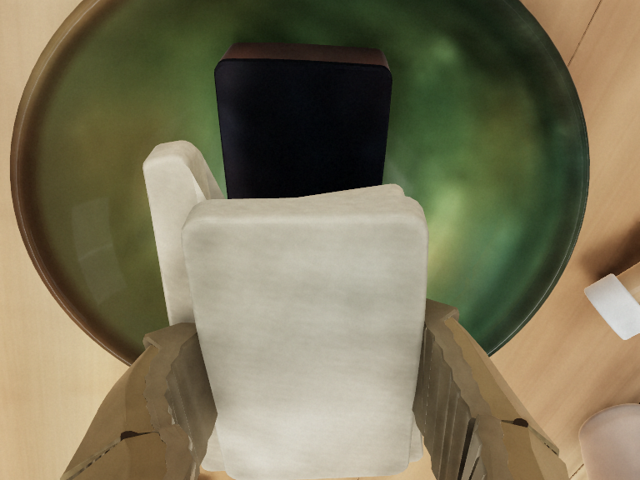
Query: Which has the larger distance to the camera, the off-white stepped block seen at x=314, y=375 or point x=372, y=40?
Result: point x=372, y=40
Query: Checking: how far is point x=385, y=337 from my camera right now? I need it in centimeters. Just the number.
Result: 12.2
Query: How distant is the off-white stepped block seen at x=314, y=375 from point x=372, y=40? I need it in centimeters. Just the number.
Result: 12.1
